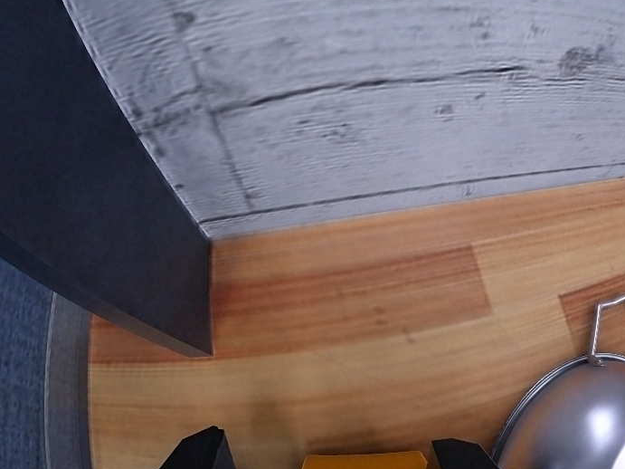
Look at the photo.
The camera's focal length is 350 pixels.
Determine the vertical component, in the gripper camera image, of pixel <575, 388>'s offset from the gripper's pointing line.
0.009 meters up
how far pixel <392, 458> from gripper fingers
About 0.021 meters
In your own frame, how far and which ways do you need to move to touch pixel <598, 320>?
0.101 meters to the right / 0.021 meters up / 0.034 meters forward
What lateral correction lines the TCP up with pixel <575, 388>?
0.078 meters to the right
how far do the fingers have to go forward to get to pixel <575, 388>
About 0.012 meters
